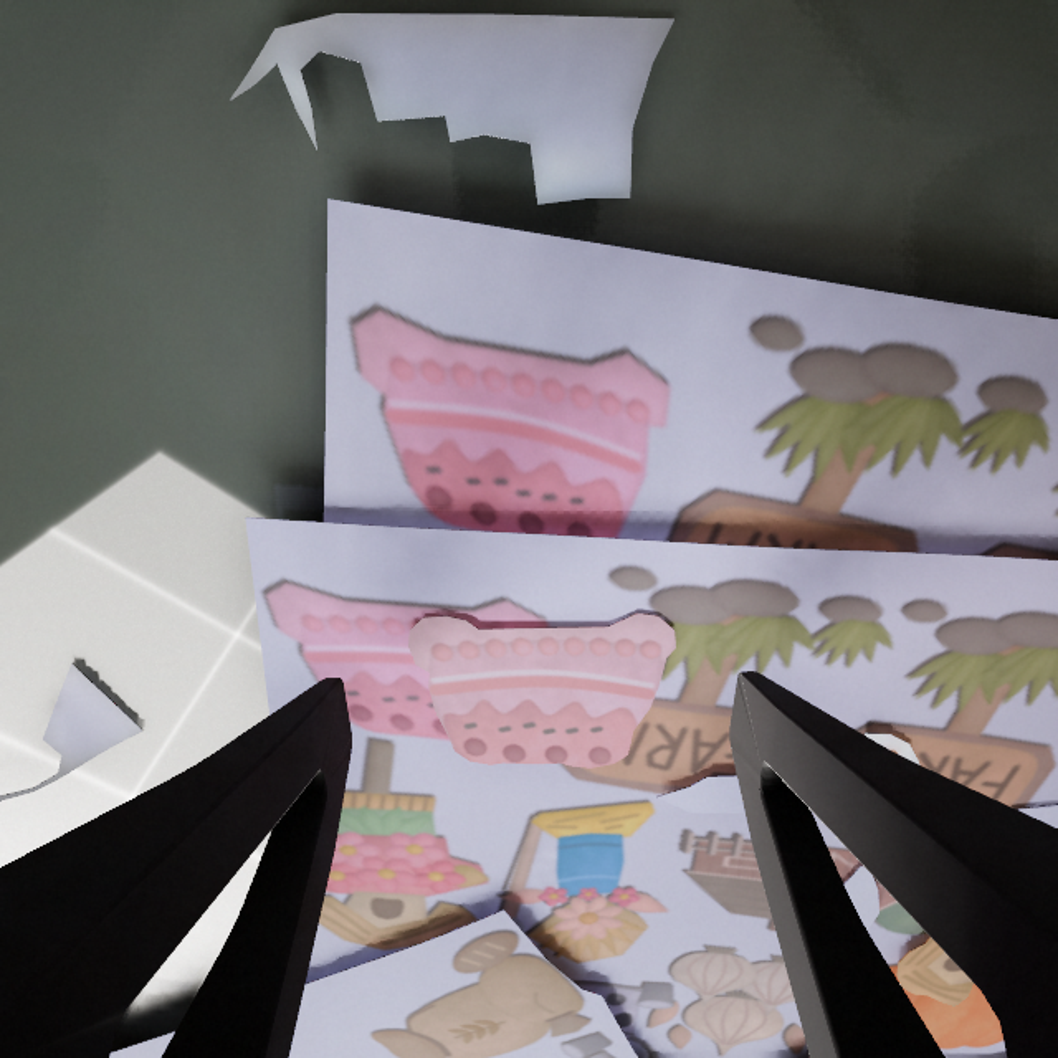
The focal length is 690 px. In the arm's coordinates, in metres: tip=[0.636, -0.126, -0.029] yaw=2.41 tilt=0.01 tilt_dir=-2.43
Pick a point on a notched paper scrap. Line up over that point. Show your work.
Notched paper scrap: pixel (586, 134)
Spot straight below the gripper: (539, 665)
Error right in the picture ≈ 0.007 m
Error up in the picture ≈ 0.082 m
Picture right, in the arm's axes = (cos(yaw), sin(yaw)) = (cos(2.41), sin(2.41)) = (-0.744, 0.668)
Picture up, in the arm's axes = (-sin(yaw), cos(yaw)) = (-0.668, -0.744)
Move = error right × picture right + error up × picture up = 0.007 × (-0.744, 0.668) + 0.082 × (-0.668, -0.744) = (-0.060, -0.056) m
Goal = tip + move = (0.636, -0.126) + (-0.060, -0.056) = (0.576, -0.182) m
Length of the move = √((-0.060)² + (-0.056)²) = 0.082 m
Lined up before the move (within 0.02 m)? 0.082 ≥ 0.02, so no
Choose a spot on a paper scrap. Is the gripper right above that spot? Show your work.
Paper scrap: pixel (71, 719)
Spot straight below the gripper: (539, 665)
Error right in the picture ≈ -0.092 m
Error up in the picture ≈ -0.016 m
Picture right, in the arm's axes = (cos(yaw), sin(yaw)) = (cos(2.41), sin(2.41)) = (-0.744, 0.668)
Picture up, in the arm's axes = (-sin(yaw), cos(yaw)) = (-0.668, -0.744)
Move = error right × picture right + error up × picture up = -0.092 × (-0.744, 0.668) + (-0.016) × (-0.668, -0.744) = (0.079, -0.050) m
Goal = tip + move = (0.636, -0.126) + (0.079, -0.050) = (0.715, -0.176) m
Length of the move = √(0.079² + (-0.050)²) = 0.093 m
Lined up (within 0.02 m)? 0.093 ≥ 0.02, so no
